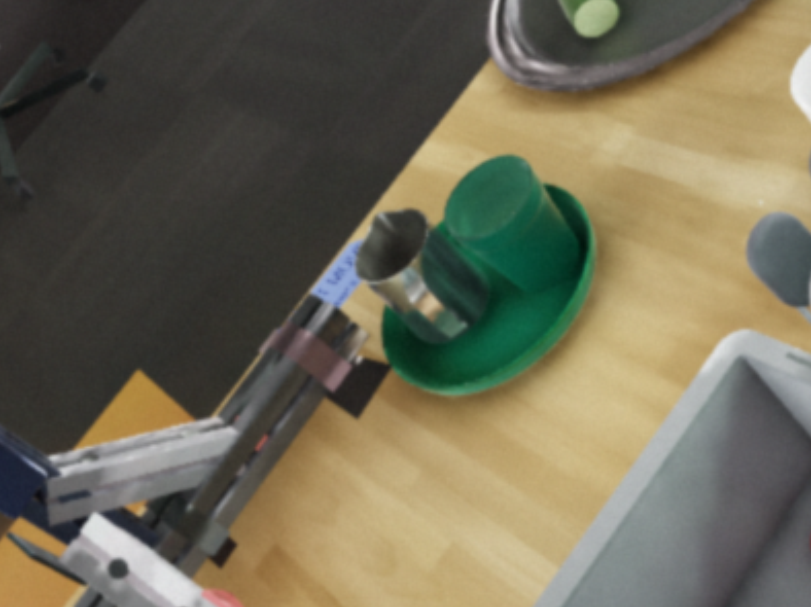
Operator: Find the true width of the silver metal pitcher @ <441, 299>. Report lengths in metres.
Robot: 0.066
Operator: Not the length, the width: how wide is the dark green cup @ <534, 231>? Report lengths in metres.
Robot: 0.063
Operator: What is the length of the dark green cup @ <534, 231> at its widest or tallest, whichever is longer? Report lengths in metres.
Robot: 0.105
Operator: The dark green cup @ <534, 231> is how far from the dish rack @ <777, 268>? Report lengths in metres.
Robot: 0.249
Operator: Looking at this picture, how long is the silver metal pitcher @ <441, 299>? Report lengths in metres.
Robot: 0.109
